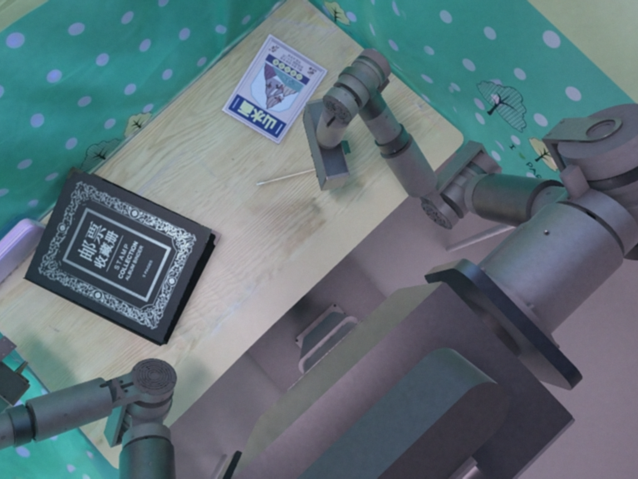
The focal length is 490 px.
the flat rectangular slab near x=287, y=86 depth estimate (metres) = 1.106
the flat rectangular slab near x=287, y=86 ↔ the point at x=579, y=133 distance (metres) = 0.683
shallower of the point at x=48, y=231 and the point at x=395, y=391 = point at x=395, y=391
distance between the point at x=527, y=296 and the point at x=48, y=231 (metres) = 0.907
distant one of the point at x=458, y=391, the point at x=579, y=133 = point at x=579, y=133
